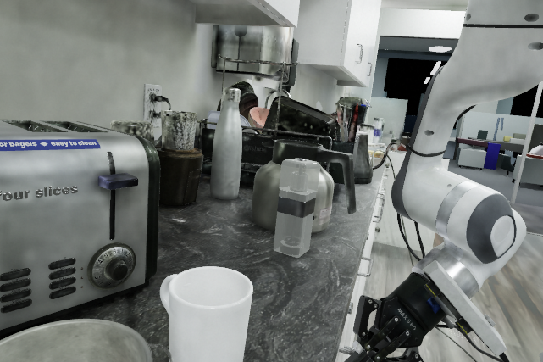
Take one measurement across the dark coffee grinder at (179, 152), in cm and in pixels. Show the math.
True size: about 20.1 cm
Edge pixels: (179, 111), (179, 205)
Size in pixels = 205 - 111 = 94 px
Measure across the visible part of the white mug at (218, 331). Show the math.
True size: about 6.6 cm
Edge pixels: (168, 331), (247, 331)
Size in pixels = 247 - 168 = 79 px
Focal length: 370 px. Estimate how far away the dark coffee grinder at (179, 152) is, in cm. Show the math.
Depth = focal length * true size / size in pixels = 370 * 20.1 / 94 = 79.1 cm
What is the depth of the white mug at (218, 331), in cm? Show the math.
Depth = focal length * true size / size in pixels = 370 * 6.6 / 79 = 30.9 cm
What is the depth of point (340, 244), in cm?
67.1
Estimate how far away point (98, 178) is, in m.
0.37
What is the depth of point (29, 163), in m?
0.33
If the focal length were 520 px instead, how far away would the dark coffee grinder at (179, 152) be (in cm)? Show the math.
Depth = focal length * true size / size in pixels = 520 * 20.1 / 94 = 111.2 cm
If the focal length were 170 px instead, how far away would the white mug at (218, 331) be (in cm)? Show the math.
Depth = focal length * true size / size in pixels = 170 * 6.6 / 79 = 14.2 cm
